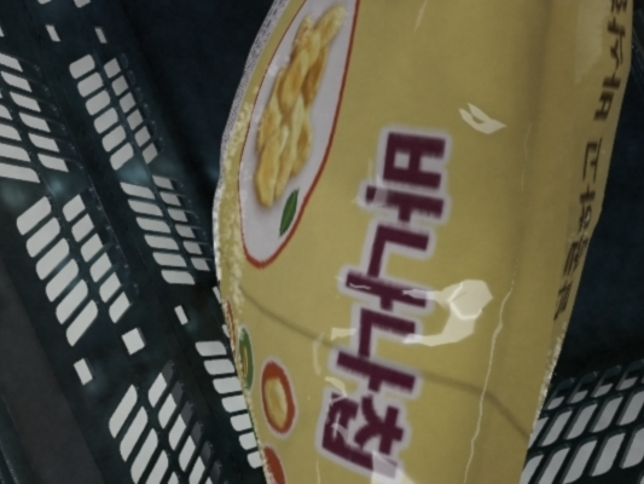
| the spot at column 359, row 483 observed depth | 134 mm |
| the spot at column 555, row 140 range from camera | 104 mm |
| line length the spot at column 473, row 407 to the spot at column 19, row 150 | 323 mm |
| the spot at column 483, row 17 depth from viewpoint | 110 mm |
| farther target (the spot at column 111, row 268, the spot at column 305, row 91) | the spot at column 111, row 268 |
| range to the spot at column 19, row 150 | 383 mm |
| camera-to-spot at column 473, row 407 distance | 122 mm |
